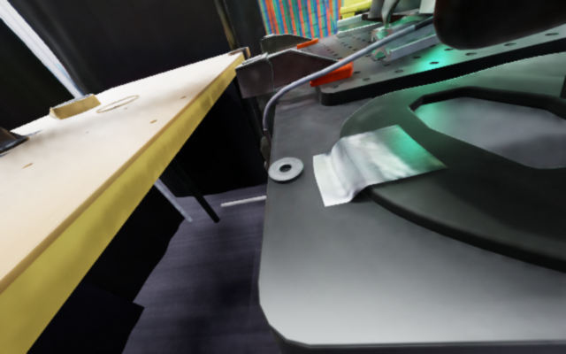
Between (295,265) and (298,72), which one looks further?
(298,72)

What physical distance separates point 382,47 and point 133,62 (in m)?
0.923

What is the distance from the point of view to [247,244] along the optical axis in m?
1.064

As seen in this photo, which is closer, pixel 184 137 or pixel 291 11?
pixel 184 137

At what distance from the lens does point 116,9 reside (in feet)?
2.048

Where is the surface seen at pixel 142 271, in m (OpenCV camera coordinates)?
(-0.775, 0.521, 1.029)

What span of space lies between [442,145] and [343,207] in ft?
0.175

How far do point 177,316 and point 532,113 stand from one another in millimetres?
1201

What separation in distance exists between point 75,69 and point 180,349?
1.223 metres

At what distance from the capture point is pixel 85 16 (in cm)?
64.0

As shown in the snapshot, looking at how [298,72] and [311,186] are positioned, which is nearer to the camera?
[311,186]

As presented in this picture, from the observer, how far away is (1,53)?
2.126ft

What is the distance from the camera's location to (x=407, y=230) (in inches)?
2.60

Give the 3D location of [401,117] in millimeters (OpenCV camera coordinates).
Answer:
(69, -35, 108)

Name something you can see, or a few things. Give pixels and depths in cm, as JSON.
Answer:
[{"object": "washer", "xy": [293, 161], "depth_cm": 10.8}, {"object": "black clamp", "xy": [286, 41], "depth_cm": 34.0}]

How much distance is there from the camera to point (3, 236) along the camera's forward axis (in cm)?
9.9

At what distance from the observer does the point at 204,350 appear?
745mm

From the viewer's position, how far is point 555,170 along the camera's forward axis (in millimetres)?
62
